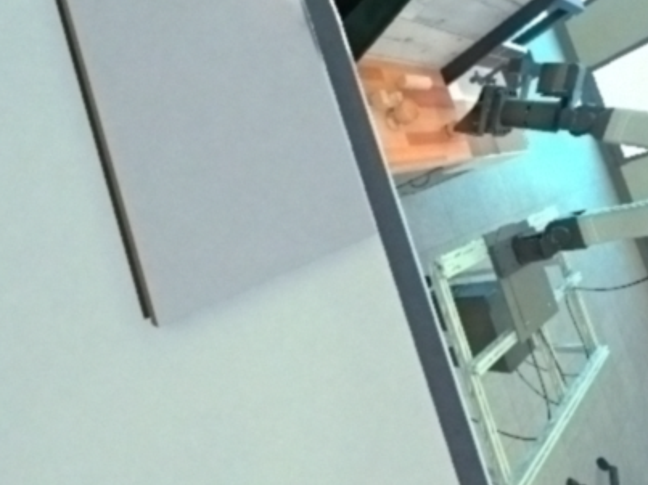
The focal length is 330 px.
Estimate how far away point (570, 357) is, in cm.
196.0
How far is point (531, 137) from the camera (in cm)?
242.3
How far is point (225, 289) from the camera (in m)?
0.258
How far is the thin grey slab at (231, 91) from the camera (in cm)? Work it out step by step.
Real size ≈ 21.9 cm
Edge pixels: (91, 131), (321, 67)
Apparent size = sqrt((321 - 91)^2 + (131 - 67)^2) = 239 px
Depth = focal length * real size / apparent size = 330 * 21.9 / 239 = 30.2 cm
